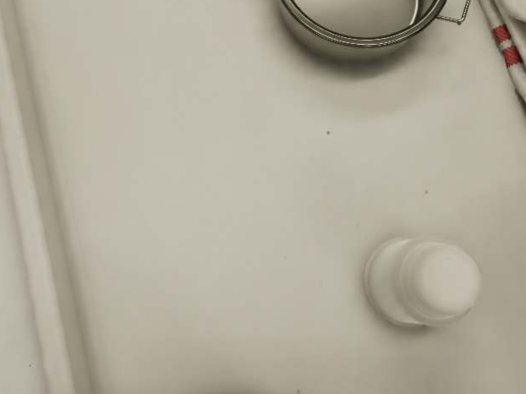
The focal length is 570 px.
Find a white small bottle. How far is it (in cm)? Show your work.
Position in the image: (399, 270)
Endpoints: (421, 235), (421, 324)
Size in pixels = 324 - 235 = 89 px
Physical size ~ 3.9 cm
Depth = focal length * physical size / size in pixels = 570 * 3.9 / 89 = 25.0 cm
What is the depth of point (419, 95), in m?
0.332
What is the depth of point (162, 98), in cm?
33.2
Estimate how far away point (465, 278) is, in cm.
23.7
